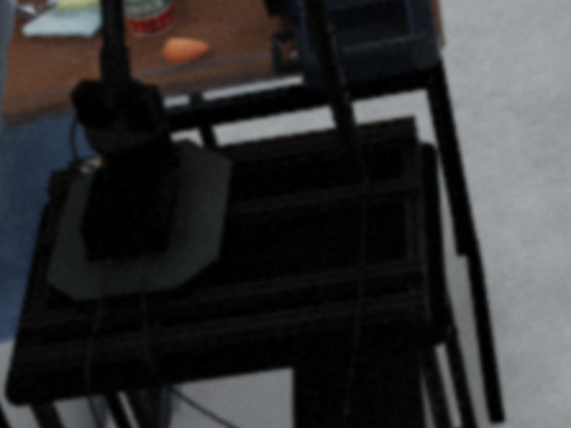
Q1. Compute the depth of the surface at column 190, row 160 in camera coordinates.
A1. 2.09 meters or so.

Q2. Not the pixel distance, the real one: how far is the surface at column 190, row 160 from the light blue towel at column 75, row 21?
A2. ~0.35 meters

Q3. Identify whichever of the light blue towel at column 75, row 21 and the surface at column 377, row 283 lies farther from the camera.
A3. the light blue towel at column 75, row 21

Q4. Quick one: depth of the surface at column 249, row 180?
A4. The camera is 2.13 meters from the surface at column 249, row 180.

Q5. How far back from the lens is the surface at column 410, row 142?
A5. Approximately 2.08 meters.

